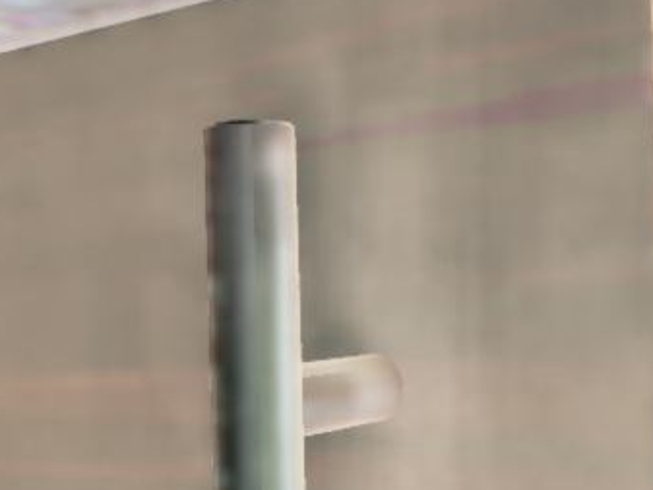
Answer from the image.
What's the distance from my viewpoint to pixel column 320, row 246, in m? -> 0.171 m
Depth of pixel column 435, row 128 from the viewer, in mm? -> 159 mm
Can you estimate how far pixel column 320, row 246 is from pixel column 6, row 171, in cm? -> 8.2 cm
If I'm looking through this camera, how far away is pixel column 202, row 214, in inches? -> 7.4 in
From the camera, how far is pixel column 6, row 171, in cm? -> 22.1 cm
